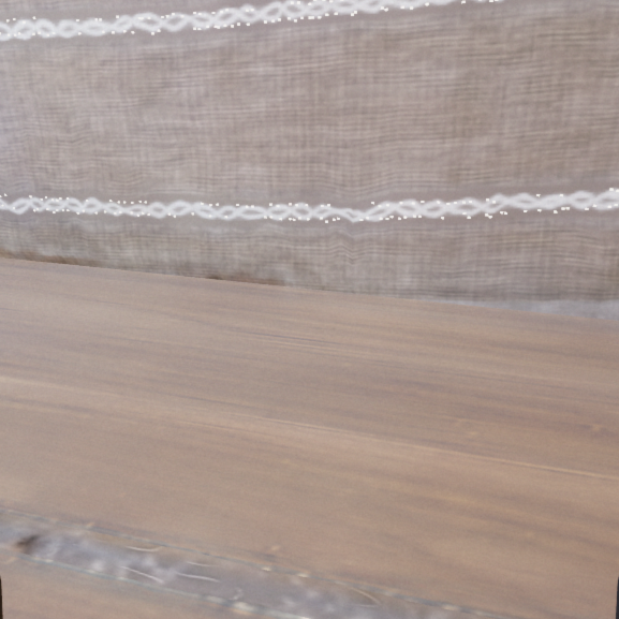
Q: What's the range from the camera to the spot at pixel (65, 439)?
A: 0.310 metres
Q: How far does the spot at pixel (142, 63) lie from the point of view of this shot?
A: 0.463 metres
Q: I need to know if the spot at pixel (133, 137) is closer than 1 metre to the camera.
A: yes
